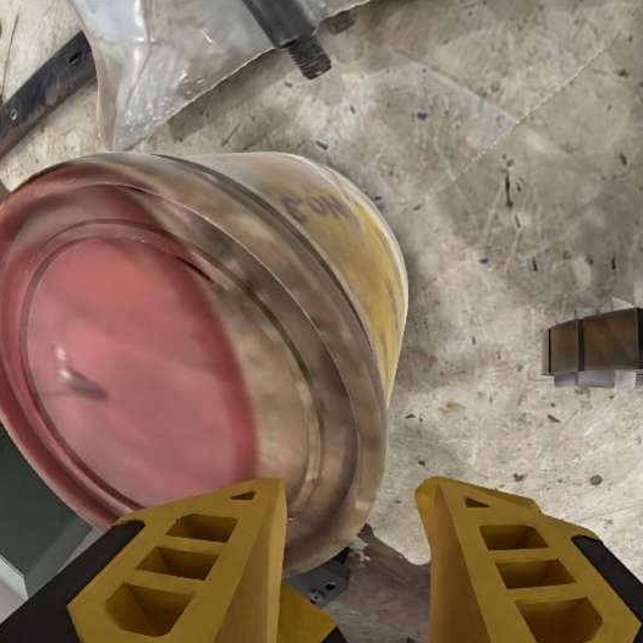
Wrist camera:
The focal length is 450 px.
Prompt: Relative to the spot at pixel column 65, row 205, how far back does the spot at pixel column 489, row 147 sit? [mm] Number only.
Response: 60

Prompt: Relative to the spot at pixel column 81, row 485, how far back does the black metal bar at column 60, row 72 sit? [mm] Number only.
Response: 37

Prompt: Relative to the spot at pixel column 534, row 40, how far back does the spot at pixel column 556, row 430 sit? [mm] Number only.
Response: 63

